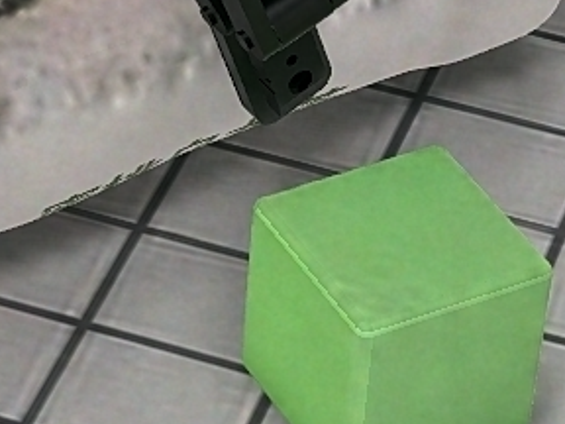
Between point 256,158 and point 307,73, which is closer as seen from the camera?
point 307,73

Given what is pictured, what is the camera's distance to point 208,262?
2.649 ft

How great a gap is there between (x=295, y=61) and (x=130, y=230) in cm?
6.7

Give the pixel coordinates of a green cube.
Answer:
(424, 371)

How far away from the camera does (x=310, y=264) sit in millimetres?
733

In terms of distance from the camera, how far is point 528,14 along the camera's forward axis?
33.63 inches

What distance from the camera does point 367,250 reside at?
738 mm

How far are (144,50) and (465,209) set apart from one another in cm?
9.0

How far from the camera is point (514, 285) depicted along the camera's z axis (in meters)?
0.734

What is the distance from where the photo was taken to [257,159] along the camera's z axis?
0.839 metres

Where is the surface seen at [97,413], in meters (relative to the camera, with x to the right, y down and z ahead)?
(-0.042, 0.046, 0.764)

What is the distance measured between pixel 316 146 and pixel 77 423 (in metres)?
0.118

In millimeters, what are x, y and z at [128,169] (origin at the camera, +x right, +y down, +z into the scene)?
(-37, -10, 803)

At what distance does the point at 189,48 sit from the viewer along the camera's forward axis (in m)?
0.796

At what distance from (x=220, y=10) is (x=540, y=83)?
141mm

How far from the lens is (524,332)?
745 mm
